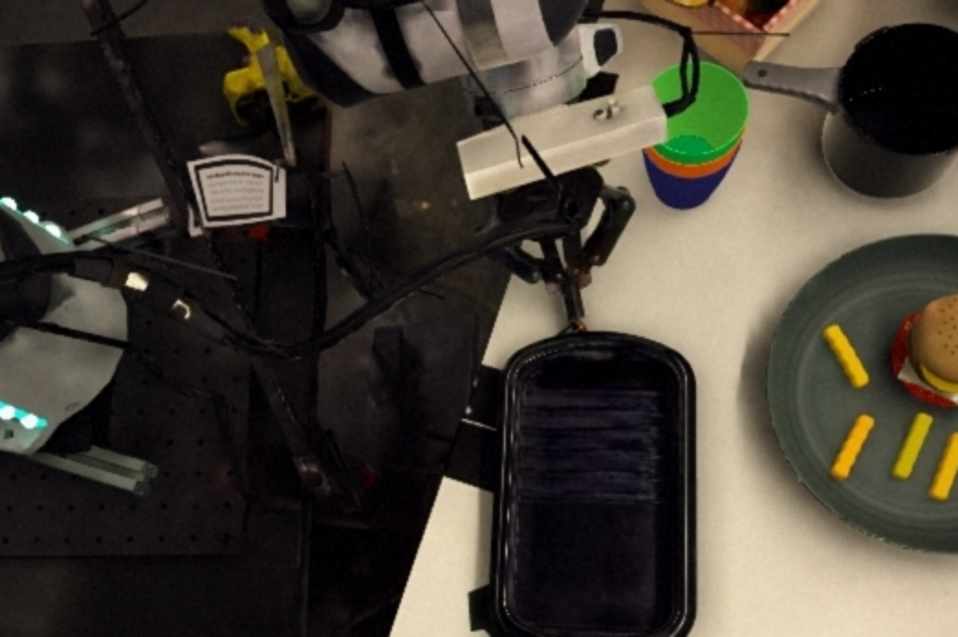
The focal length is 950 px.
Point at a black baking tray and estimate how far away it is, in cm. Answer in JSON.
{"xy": [629, 469], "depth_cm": 75.1}
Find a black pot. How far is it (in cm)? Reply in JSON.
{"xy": [900, 75], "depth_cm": 78.7}
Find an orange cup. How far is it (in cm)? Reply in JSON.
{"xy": [713, 167], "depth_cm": 71.4}
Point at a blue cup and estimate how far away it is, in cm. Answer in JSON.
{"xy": [664, 187], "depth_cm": 75.6}
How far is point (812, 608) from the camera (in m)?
0.715
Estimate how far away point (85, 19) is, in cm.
185.6
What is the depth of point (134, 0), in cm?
185.3
